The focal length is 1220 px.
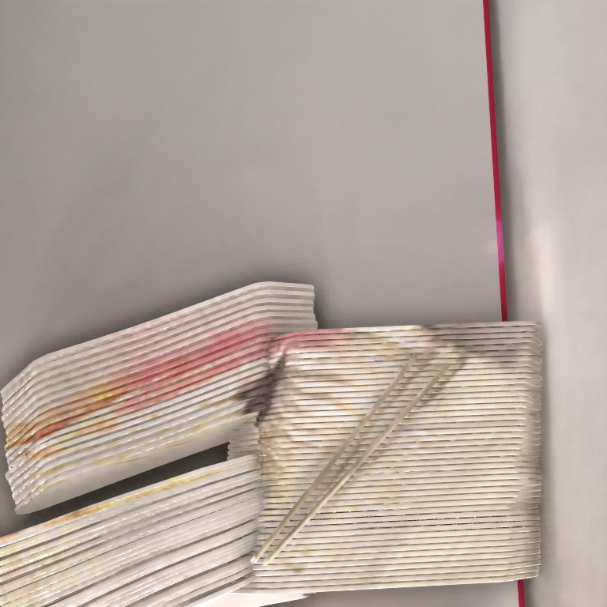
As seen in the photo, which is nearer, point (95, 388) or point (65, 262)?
point (95, 388)

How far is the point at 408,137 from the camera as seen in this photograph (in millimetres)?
379

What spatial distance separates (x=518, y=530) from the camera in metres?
0.339

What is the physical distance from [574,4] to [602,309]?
3.05 inches

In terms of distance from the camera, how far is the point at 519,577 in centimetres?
34.1

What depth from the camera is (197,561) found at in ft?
1.084

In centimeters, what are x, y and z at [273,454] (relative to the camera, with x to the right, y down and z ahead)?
(-0.8, 4.2, 33.7)

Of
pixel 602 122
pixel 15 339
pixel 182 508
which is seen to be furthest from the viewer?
pixel 15 339

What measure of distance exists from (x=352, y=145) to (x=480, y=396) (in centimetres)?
9.1

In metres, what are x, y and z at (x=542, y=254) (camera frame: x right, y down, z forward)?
(0.067, -0.014, 0.343)

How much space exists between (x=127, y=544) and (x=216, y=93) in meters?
0.140

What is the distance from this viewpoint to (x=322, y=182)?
375mm

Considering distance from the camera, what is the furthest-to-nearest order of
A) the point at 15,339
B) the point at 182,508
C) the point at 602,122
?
the point at 15,339
the point at 182,508
the point at 602,122

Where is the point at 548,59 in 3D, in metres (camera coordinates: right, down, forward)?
(0.066, -0.066, 0.330)

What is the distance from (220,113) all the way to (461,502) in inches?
5.48

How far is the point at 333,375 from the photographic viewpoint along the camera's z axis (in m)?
0.338

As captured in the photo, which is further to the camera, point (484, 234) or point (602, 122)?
point (484, 234)

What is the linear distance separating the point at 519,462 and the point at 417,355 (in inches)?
1.64

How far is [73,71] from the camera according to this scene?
37.5 cm

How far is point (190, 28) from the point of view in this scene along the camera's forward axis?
378 mm

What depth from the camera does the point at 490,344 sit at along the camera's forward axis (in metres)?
0.340

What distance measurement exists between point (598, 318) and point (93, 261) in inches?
6.10

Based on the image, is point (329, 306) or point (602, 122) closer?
point (602, 122)
